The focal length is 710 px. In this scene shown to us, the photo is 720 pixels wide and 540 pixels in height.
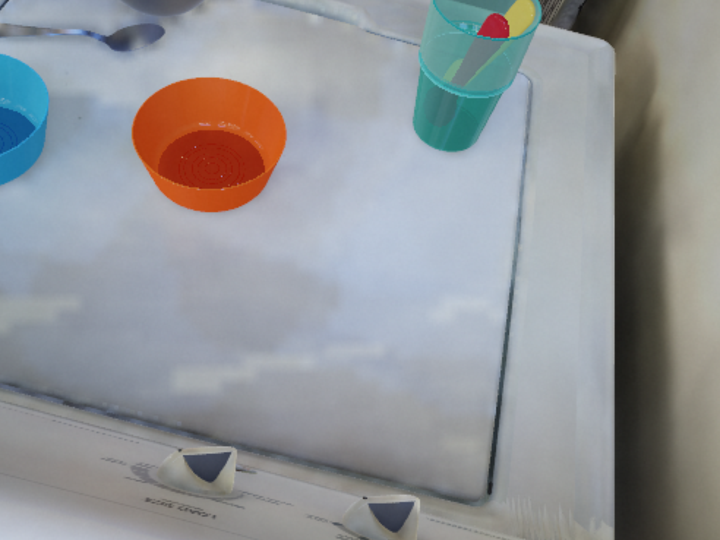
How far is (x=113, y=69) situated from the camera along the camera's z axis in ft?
2.09

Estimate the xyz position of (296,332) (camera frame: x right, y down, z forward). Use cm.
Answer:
(-4.7, 4.6, 52.4)

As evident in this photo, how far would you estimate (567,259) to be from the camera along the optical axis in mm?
594

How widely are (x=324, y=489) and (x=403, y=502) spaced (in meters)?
0.09

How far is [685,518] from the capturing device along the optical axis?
0.50 metres

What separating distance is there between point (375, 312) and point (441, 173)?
15.7 cm

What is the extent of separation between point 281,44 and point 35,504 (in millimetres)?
517

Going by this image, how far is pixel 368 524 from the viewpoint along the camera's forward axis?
0.34 meters

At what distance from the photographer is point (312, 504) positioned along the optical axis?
0.38m

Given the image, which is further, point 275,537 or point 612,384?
point 612,384

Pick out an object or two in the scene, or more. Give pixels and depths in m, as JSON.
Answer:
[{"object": "small washer knob", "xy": [387, 515], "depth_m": 0.351}, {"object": "orange bowl", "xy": [233, 128], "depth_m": 0.616}, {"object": "green cup", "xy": [460, 69], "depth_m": 0.546}, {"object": "metal spoon", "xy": [133, 34], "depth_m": 0.652}]

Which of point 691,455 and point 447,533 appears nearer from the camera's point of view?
point 447,533

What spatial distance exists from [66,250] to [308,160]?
210 millimetres

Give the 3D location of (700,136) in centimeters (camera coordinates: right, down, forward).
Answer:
(30.6, -12.0, 63.3)

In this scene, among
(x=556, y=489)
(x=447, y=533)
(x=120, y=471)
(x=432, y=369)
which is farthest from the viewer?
(x=432, y=369)

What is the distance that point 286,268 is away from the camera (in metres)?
0.55

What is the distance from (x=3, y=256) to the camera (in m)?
0.52

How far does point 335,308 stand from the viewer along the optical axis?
0.54 m
